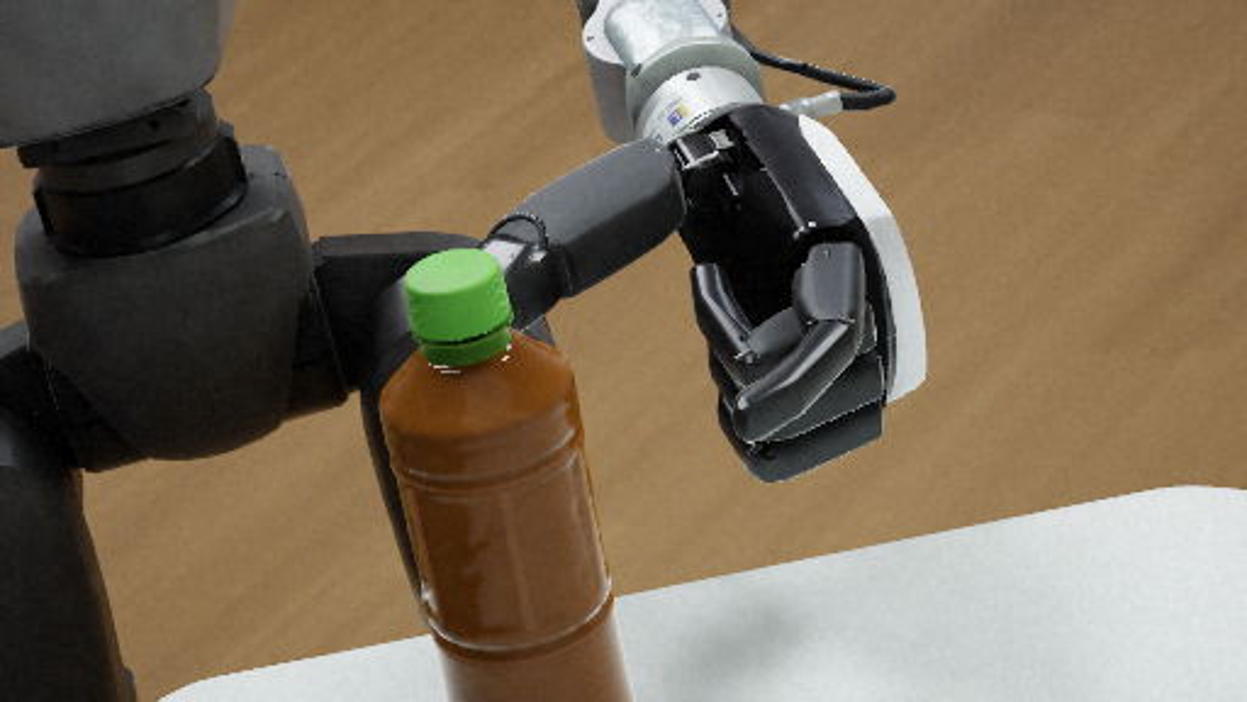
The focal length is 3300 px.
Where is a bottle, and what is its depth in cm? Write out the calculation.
Pixel: (495, 398)
Edges: (409, 538), (594, 501)
Apparent size = √((594 - 409)² + (538 - 501)²) = 189 px
Real size ≈ 5.9 cm
Distance = focal length · real size / apparent size = 3300 · 5.9 / 189 = 103.0 cm
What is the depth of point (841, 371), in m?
1.08
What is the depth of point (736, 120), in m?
1.17
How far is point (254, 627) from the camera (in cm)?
266.8
